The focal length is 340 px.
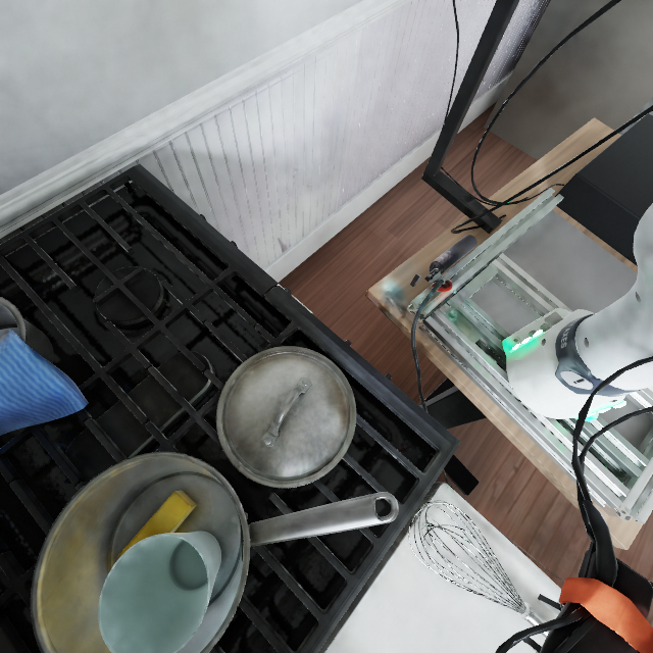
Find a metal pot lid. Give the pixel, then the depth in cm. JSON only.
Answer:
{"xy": [291, 428], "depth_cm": 45.4}

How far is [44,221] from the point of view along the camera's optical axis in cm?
56.7

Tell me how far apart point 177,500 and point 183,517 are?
21 mm

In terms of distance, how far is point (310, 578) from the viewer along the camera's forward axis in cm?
43.4

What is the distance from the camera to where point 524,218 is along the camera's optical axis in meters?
0.772

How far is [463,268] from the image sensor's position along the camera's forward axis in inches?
27.69

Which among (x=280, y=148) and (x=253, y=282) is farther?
(x=280, y=148)

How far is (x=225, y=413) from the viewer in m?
0.469

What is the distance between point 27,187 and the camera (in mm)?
611

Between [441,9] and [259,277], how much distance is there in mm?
1324

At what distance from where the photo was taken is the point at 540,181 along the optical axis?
45.4 centimetres

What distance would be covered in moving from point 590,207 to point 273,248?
1059mm

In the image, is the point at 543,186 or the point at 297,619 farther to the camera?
the point at 543,186

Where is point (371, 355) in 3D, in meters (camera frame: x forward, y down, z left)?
(1.525, 0.132, -0.206)

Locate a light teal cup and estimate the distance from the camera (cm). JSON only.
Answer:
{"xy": [177, 591], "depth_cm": 37.0}

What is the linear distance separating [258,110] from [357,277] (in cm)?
92.3

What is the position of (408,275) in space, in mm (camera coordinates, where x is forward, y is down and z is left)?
(757, -114, -185)

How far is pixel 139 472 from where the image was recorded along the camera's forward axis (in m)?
0.381

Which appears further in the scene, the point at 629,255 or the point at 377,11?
the point at 377,11

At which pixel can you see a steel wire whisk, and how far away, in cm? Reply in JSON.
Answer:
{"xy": [532, 615], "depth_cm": 40.9}
